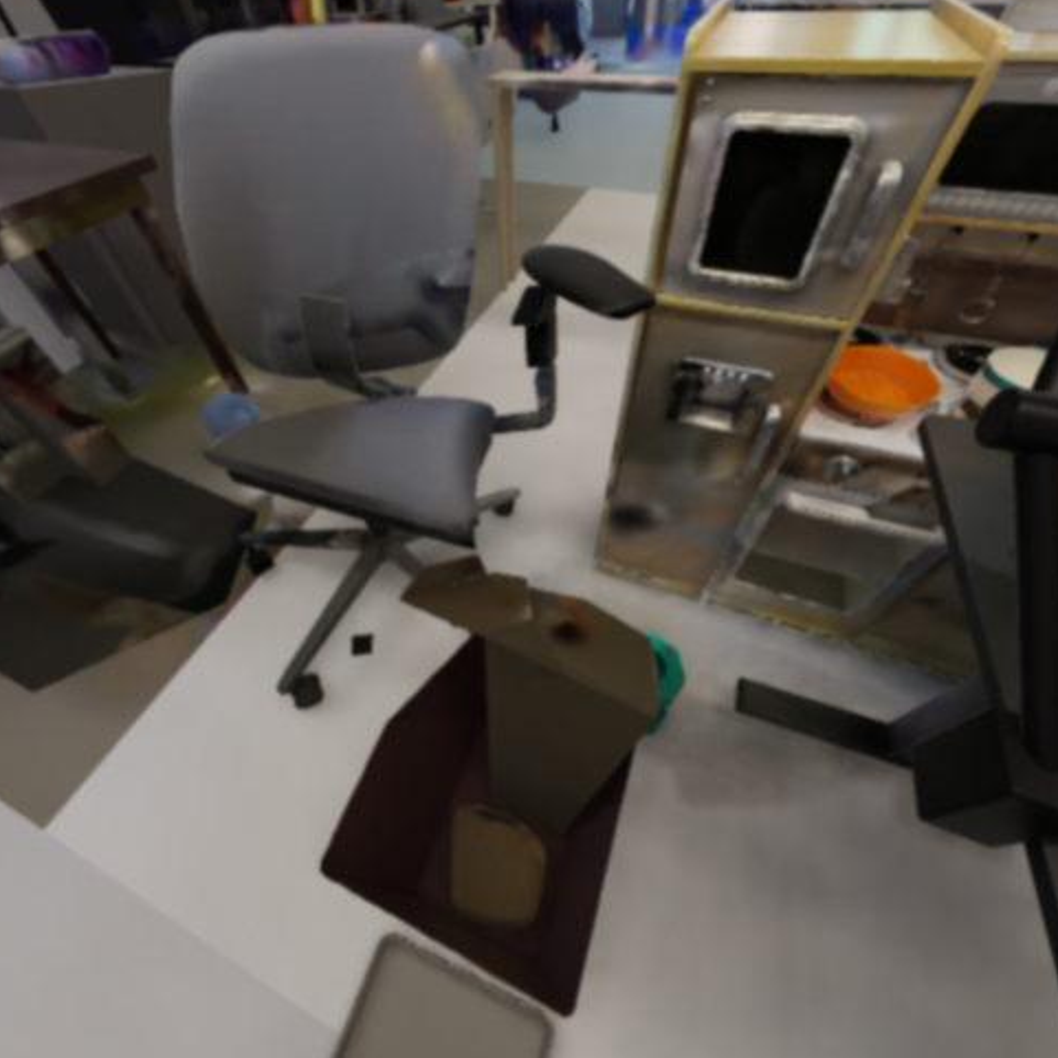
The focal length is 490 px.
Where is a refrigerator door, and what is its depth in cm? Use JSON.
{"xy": [698, 456], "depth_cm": 88.9}
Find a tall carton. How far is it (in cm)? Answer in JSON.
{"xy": [570, 685], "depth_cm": 59.9}
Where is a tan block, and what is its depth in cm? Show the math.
Pixel: (504, 847)
Edge pixels: (451, 866), (544, 866)
Size in pixels = 544 - 451 = 93 px
True size ~ 15.8 cm
Depth = focal length * true size / size in pixels = 490 * 15.8 / 93 = 83.2 cm
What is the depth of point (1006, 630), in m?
0.410
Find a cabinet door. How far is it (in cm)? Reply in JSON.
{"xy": [788, 214], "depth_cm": 58.3}
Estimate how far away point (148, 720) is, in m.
1.078
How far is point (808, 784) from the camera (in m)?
0.955
